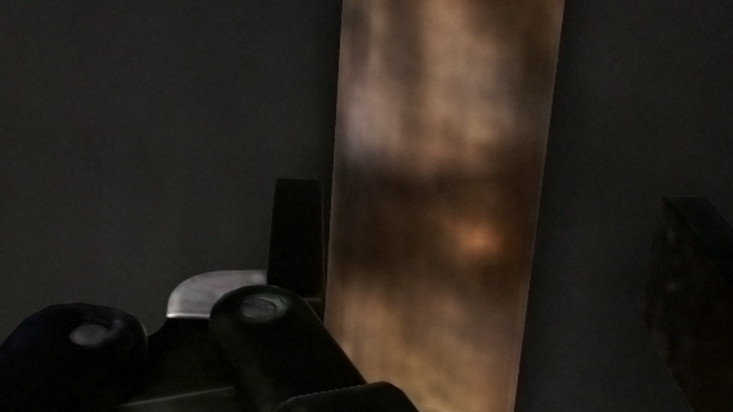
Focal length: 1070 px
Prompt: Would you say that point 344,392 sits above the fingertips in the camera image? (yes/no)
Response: No.

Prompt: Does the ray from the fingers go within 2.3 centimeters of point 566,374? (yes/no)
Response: No.

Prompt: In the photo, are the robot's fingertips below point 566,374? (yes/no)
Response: No.

